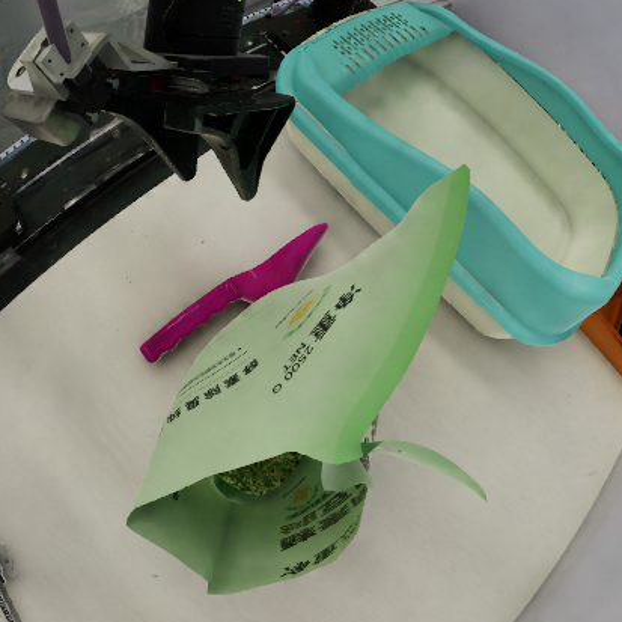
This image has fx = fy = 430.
(1) What's the distance from my viewpoint to the point at [47, 618]?
Solution: roughly 320 millimeters
(2) What's the distance from my viewpoint to the magenta scoop @ [297, 250]?
Solution: roughly 412 millimeters
(3) What's the distance from my viewpoint to the point at [613, 169]?
Solution: roughly 465 millimeters
(4) What's the distance from my viewpoint to the point at [67, 463]?
Solution: roughly 370 millimeters
